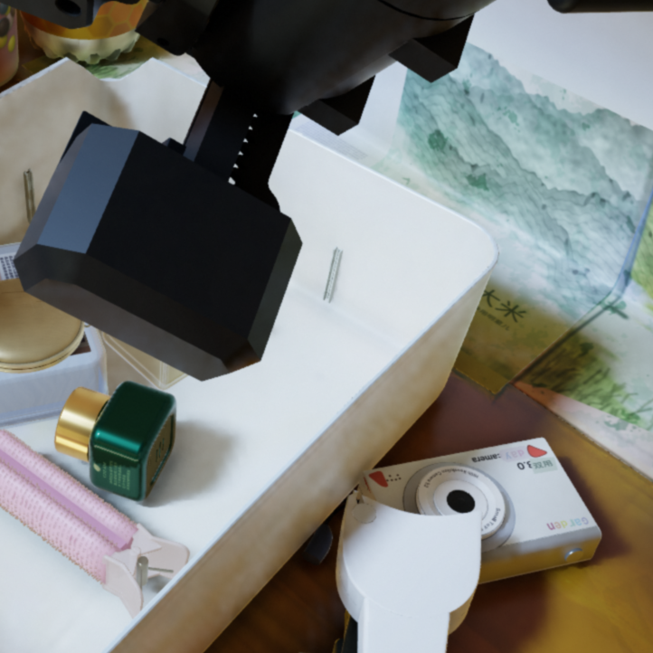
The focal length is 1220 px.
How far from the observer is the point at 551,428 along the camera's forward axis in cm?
60.4

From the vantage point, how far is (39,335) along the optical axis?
530 millimetres

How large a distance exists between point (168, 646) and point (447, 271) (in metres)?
0.233

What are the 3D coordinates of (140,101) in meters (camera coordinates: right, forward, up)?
(-0.101, 0.650, 0.122)

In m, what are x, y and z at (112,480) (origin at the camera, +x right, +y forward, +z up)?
(-0.092, 0.523, -0.066)

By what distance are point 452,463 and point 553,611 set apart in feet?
0.245

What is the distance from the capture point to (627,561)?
55.4cm

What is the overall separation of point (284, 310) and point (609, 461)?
17.7 cm

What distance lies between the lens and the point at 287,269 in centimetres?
30.0

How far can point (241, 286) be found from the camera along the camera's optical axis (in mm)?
286

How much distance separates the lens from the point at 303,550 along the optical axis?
533mm

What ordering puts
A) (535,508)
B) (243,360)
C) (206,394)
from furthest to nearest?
1. (206,394)
2. (535,508)
3. (243,360)

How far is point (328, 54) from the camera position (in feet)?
0.900

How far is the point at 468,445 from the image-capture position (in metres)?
0.589

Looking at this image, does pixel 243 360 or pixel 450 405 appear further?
pixel 450 405

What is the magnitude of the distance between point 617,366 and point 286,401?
0.578ft

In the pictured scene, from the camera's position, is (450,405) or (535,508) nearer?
(535,508)
